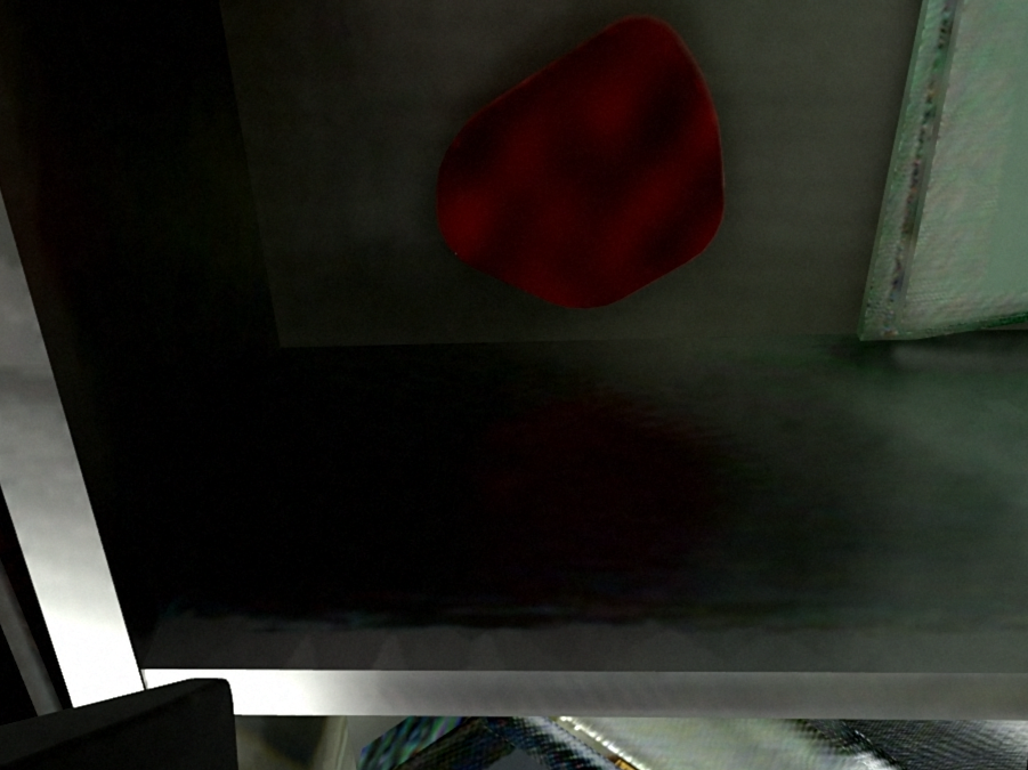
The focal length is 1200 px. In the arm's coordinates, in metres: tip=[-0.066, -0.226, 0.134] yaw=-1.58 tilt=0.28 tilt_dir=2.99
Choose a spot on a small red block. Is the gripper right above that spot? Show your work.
Small red block: pixel (567, 195)
Spot straight below the gripper: (597, 186)
Gap right in the picture ≈ -0.005 m
Gap up in the picture ≈ -0.002 m
Picture right, in the arm's axes = (cos(yaw), sin(yaw)) = (cos(-1.58), sin(-1.58)) = (-0.009, -1.000)
Picture up, in the arm's axes = (-sin(yaw), cos(yaw)) = (1.000, -0.009)
Move = gap right × picture right + gap up × picture up = -0.005 × (-0.009, -1.000) + (-0.002) × (1.000, -0.009) = (-0.002, 0.005) m
New position = tip + move = (-0.066, -0.226) + (-0.002, 0.005) = (-0.068, -0.221) m
Distance to move = √((-0.002)² + 0.005²) = 0.005 m
Lined up (within 0.02 m)? 0.005 < 0.02, so yes
